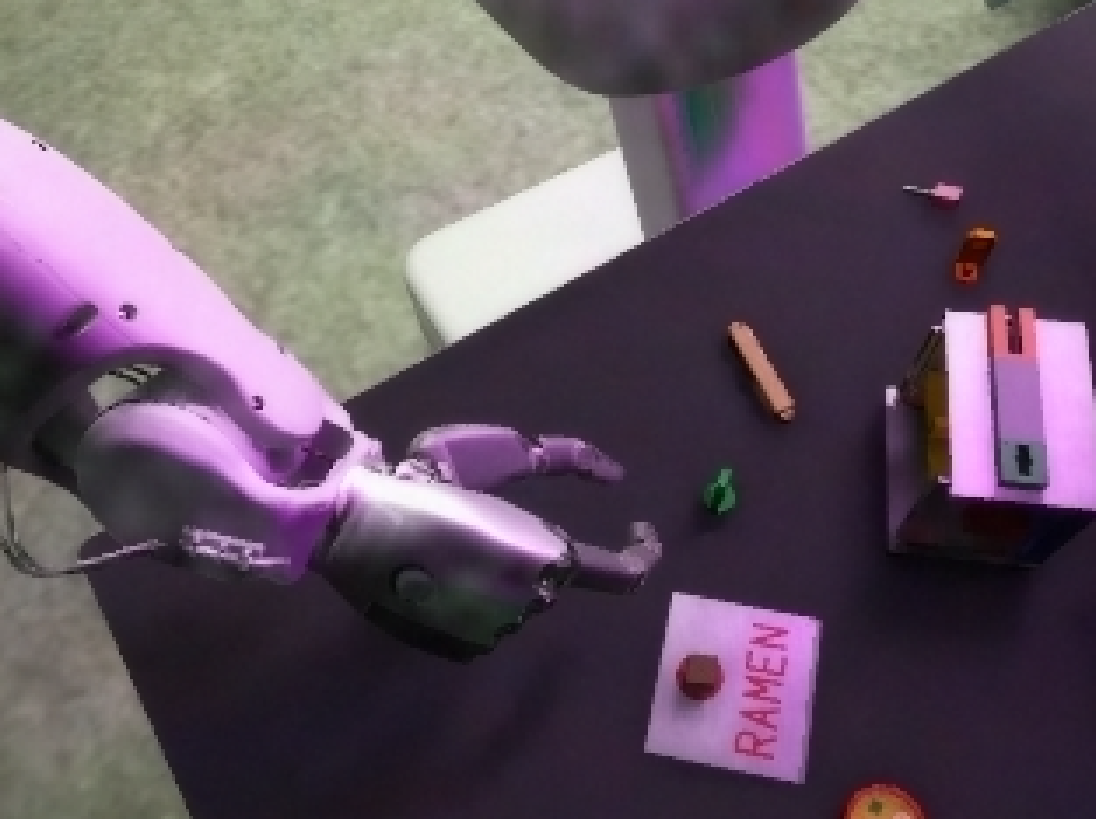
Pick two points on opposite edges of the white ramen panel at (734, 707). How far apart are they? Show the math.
True size ≈ 10.4 cm
Edge pixels: (723, 769), (753, 606)
Size in pixels = √((753 - 723)² + (769 - 606)²) = 166 px
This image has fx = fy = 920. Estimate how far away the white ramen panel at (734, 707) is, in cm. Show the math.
Distance = focal length × true size / size in pixels = 920 × 10.4 / 166 = 57.6 cm
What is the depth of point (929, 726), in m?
0.568
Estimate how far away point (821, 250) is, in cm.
72.8
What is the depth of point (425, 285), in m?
1.352
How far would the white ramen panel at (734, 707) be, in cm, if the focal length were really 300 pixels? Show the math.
Distance = focal length × true size / size in pixels = 300 × 10.4 / 166 = 18.8 cm
